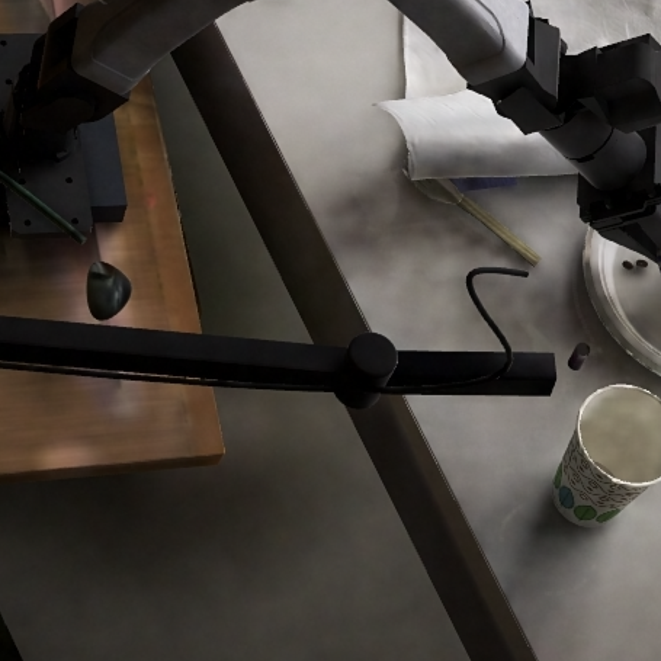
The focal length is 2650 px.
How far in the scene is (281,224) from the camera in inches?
92.04

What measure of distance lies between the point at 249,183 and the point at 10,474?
37.9 cm

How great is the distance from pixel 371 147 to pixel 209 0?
319 millimetres

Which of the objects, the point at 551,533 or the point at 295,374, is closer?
the point at 295,374

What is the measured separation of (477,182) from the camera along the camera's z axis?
2320mm

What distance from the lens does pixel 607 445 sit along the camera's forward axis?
7.182ft

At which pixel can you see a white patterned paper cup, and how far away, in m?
[600, 448], 2.194 m

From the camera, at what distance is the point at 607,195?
2217 mm

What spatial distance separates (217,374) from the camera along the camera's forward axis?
1723mm

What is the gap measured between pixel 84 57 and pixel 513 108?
34.4cm

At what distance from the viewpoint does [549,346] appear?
2.262 m

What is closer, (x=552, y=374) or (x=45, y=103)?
(x=552, y=374)

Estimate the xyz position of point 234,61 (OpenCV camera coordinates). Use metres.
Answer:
(-0.084, -0.236, 2.328)

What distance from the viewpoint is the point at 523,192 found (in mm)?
2331

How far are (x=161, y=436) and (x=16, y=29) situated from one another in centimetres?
41.2

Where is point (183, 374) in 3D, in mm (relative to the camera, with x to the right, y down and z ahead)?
(-95, 28, 1722)

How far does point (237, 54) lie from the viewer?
2332 millimetres

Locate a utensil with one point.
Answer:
[449,191]

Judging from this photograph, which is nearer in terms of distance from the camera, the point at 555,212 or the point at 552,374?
the point at 552,374
